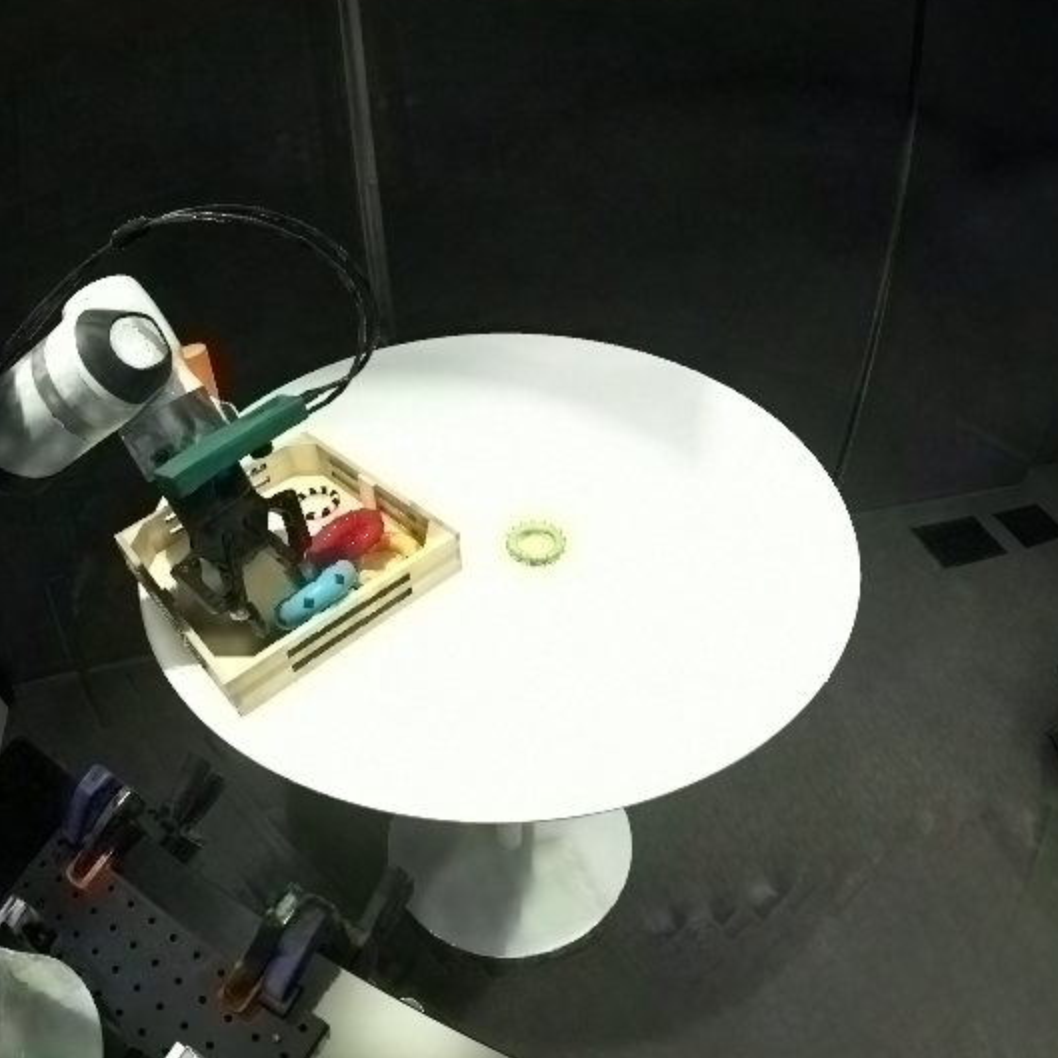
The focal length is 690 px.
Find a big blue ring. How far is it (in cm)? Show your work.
Location: (299, 603)
Edges: (276, 625), (355, 564)
Size in the image = sqrt((355 - 276)^2 + (625 - 564)^2) = 100 px
Physical size ≈ 9.6 cm
Depth = focal length * physical size / size in the image = 690 * 9.6 / 100 = 66.2 cm
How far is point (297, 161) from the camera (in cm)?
119.0
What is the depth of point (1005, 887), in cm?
139.1
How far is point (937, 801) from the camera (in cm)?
159.5
